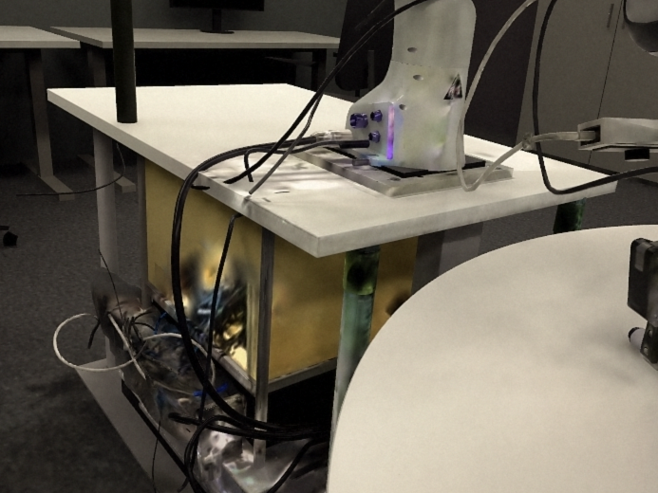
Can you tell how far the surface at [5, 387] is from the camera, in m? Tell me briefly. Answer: It's about 1.701 meters away.
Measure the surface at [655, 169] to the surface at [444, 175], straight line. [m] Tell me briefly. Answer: Roughly 0.463 meters in a straight line.
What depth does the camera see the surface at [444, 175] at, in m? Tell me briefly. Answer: It's about 0.919 meters away.
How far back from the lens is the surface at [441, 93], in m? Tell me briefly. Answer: That's 0.890 meters.
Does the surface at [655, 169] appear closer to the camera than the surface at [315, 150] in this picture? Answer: yep
